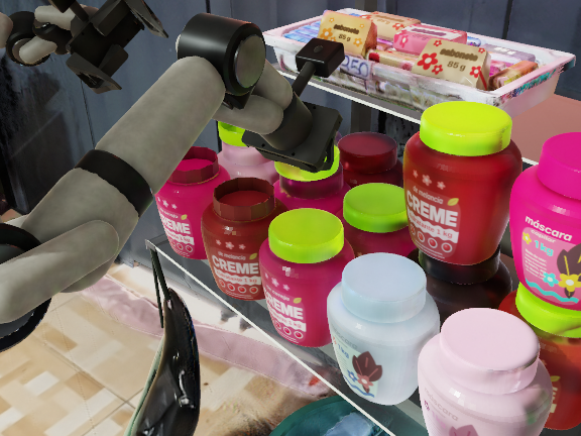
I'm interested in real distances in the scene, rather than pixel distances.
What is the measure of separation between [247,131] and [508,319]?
34.1 cm

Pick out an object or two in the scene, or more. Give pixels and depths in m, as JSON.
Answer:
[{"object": "red jar", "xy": [457, 231], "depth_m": 0.655}, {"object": "beige soap bar", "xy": [448, 65], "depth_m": 0.787}]

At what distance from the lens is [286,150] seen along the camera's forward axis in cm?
70.8

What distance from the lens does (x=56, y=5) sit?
0.836m

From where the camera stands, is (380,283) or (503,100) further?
(503,100)

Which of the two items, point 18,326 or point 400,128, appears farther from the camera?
point 400,128

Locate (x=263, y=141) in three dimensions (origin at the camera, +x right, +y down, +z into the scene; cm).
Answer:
(-3.0, -8.4, 72.4)

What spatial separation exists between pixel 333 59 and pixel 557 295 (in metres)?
0.334

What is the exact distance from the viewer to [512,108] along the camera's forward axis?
2.645 feet

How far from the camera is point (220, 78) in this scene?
21.91 inches

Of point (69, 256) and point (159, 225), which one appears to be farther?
point (159, 225)

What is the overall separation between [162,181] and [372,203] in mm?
345

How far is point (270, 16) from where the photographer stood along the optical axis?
52.85 inches

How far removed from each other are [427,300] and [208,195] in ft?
1.173

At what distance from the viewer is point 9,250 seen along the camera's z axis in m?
0.423

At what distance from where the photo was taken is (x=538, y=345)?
58.1cm

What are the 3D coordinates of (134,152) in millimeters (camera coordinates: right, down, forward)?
(-119, -50, 499)

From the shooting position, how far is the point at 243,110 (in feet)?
2.103
